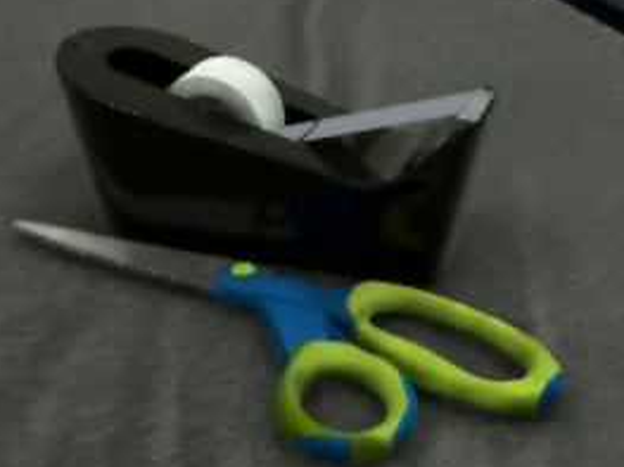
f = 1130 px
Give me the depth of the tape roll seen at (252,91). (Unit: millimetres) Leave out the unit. 398
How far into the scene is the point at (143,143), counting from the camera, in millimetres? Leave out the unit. 394
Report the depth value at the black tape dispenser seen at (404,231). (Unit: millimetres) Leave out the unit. 383
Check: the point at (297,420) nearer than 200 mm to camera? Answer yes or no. No.
